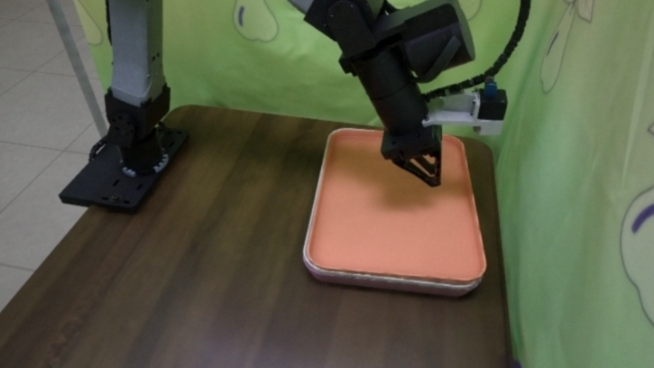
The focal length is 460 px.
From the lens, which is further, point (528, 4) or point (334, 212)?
point (334, 212)

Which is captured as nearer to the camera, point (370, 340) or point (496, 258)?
point (370, 340)

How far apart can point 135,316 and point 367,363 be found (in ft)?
0.94

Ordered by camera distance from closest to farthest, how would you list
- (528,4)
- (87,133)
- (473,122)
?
(528,4) < (473,122) < (87,133)

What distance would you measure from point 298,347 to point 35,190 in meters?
1.70

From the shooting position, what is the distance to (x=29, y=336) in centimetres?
53.0

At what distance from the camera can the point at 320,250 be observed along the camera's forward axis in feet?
1.93

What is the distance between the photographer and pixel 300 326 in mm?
545

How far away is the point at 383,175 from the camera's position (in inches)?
27.75

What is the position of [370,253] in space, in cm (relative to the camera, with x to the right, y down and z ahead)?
(5.6, 8.9, 58.3)

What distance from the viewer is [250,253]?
62.8 cm

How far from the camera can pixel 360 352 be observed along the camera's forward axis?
1.710ft

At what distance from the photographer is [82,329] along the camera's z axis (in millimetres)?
538

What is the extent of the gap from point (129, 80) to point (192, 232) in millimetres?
224

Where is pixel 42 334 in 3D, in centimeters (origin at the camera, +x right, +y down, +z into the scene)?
(-33.5, 17.7, 53.3)

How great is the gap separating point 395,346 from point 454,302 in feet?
0.33

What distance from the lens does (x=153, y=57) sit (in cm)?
59.4
